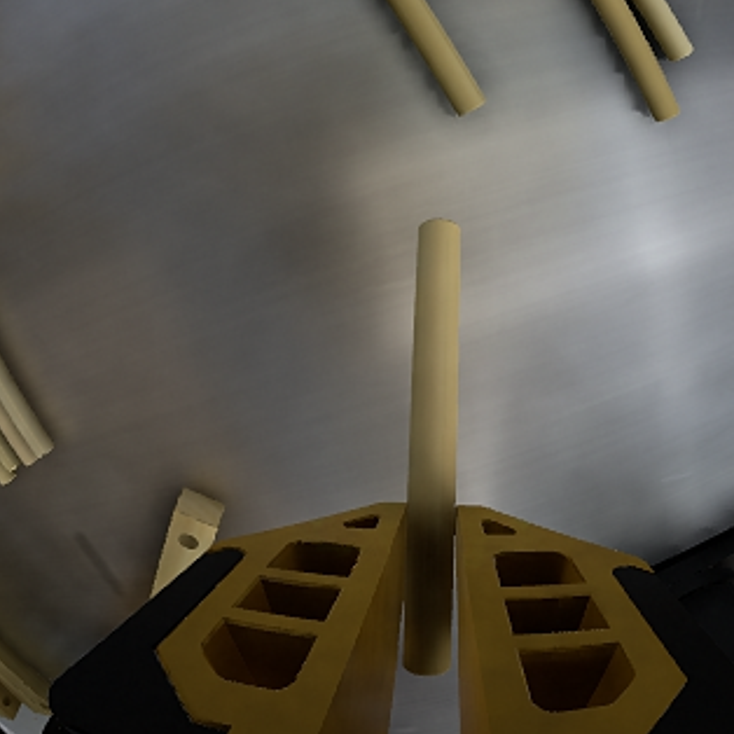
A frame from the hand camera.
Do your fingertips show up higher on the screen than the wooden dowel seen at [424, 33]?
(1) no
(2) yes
1
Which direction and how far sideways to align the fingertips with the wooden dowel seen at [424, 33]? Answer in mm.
4mm left
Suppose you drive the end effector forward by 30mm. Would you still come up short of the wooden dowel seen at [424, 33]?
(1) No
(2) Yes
2
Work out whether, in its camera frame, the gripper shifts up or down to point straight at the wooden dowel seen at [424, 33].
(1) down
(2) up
2
